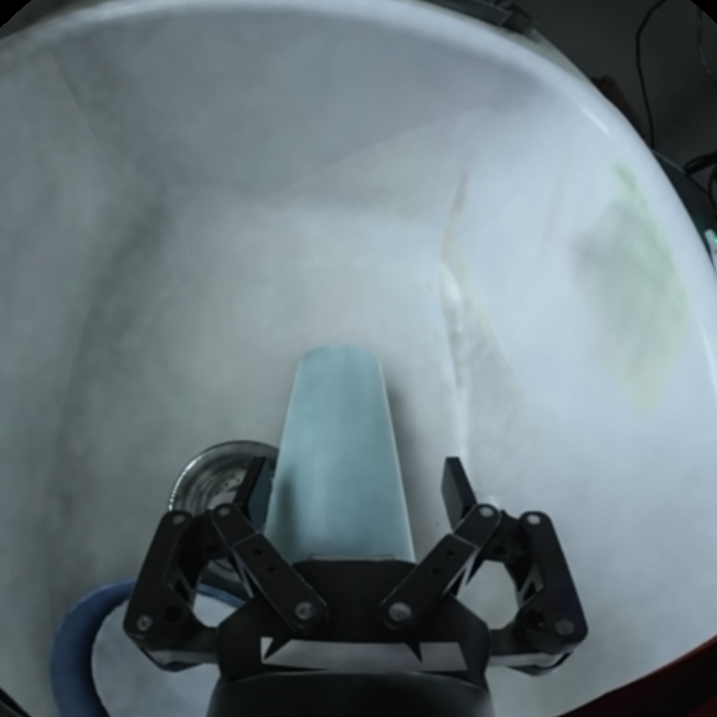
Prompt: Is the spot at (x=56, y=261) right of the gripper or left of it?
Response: left

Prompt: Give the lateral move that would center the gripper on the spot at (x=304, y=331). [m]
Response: left: 0.040

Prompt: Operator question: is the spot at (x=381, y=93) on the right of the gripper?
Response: yes

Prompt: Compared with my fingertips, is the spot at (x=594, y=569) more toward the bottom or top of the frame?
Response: bottom

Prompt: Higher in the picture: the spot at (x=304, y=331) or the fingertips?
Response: the spot at (x=304, y=331)

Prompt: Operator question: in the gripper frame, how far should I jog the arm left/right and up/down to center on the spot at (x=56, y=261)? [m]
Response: left: 0.212, up: 0.121

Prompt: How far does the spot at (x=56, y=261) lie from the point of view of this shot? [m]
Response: 0.174

